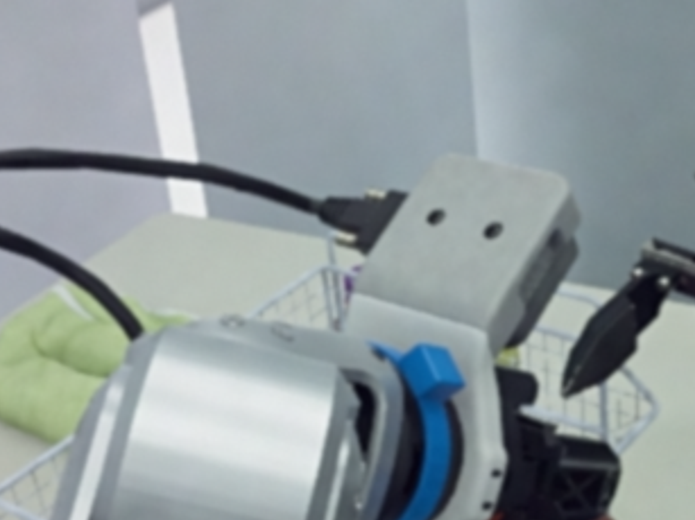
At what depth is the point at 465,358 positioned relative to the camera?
364 mm

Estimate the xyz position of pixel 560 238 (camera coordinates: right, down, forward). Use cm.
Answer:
(6.0, -0.6, 38.2)

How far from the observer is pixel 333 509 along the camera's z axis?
261mm

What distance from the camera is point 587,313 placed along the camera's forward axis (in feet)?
3.685

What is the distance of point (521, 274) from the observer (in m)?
0.368

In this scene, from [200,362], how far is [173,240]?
1.083m

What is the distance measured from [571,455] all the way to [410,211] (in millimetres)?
91

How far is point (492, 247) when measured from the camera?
0.375 metres

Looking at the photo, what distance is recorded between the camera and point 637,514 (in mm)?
889

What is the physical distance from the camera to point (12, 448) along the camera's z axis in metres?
1.046

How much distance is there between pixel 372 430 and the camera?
13.48 inches

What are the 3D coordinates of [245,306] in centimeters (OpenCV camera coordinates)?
(-9.0, 4.1, 120.2)

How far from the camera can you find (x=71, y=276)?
13.57 inches

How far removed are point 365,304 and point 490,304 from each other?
40mm

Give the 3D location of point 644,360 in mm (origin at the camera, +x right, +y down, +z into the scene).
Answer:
(231, 78, 1050)
